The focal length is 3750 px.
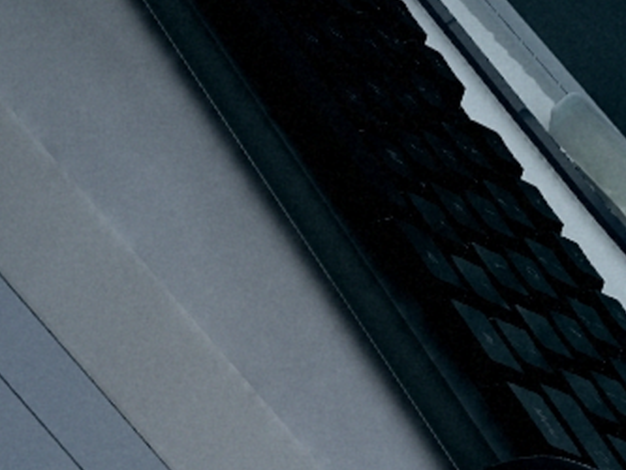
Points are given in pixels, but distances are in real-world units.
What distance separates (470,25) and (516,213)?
33.3 cm

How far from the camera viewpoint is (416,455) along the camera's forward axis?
73.7 centimetres

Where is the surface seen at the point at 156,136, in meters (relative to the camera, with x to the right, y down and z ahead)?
(-0.031, -0.020, 0.749)

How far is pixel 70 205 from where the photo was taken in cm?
67.5

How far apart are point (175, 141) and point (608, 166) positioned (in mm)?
424

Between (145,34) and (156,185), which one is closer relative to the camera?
(156,185)

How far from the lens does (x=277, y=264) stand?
29.76 inches

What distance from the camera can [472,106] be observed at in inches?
43.04

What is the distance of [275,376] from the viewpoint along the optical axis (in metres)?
0.69

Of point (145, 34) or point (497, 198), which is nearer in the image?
point (145, 34)

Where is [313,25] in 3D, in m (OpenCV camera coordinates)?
(0.000, -0.048, 0.863)

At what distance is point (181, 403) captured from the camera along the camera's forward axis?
677mm

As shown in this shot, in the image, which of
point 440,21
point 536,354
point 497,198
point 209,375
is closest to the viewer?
point 209,375

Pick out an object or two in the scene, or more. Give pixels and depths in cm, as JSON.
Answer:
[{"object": "grey rounded slab", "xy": [594, 136], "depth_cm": 116.5}, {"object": "long black cable", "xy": [438, 17], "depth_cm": 114.0}, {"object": "black computer keyboard", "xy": [497, 401], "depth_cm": 76.8}]

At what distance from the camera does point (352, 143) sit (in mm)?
811

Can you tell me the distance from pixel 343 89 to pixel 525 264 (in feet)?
0.19

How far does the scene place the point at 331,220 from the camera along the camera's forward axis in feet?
2.55

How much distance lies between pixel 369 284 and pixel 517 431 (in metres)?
0.04
